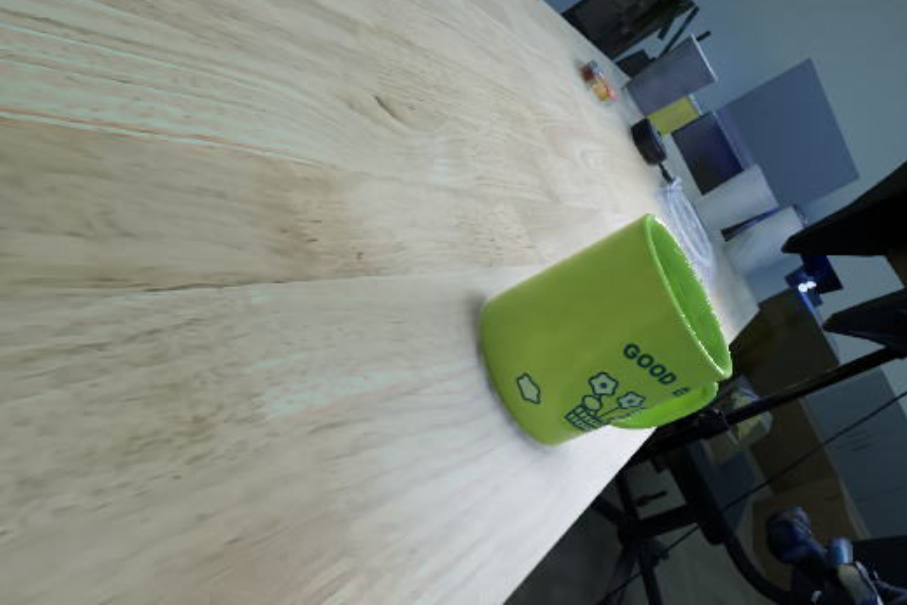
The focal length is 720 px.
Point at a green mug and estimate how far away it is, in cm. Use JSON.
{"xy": [577, 343], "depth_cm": 31.8}
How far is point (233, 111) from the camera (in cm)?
26.5
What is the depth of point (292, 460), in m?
0.21
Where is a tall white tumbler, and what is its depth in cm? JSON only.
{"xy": [750, 257], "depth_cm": 137.0}
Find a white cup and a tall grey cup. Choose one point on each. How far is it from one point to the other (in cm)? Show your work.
White cup: at (738, 201), depth ≈ 126.2 cm
Tall grey cup: at (684, 65), depth ≈ 111.5 cm
Gap across the image ≈ 23.5 cm
Depth gap = 126.2 - 111.5 = 14.7 cm
Total distance = √(gap across the image² + depth gap²) = √(23.5² + 14.7²) = 27.7 cm
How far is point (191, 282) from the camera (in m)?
0.21
